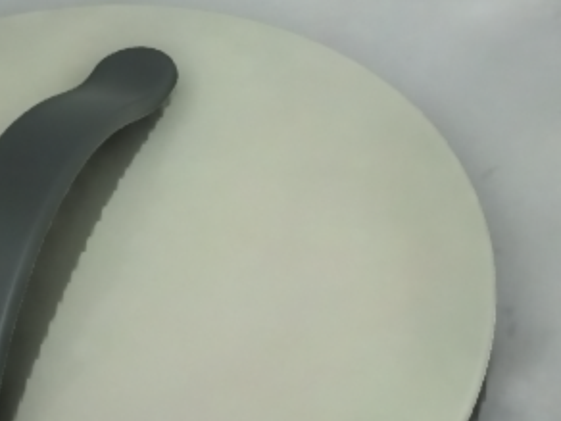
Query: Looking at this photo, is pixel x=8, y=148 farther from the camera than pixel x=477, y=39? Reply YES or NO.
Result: NO
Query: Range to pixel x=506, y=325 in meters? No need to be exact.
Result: 0.37
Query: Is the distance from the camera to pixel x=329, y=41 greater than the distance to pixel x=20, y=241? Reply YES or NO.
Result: YES
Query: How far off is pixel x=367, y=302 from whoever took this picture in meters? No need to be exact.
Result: 0.36
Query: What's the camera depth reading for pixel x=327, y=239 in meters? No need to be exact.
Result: 0.37
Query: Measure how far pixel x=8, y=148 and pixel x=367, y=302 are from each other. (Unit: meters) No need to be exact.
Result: 0.08
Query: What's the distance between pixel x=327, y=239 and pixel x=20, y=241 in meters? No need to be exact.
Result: 0.07
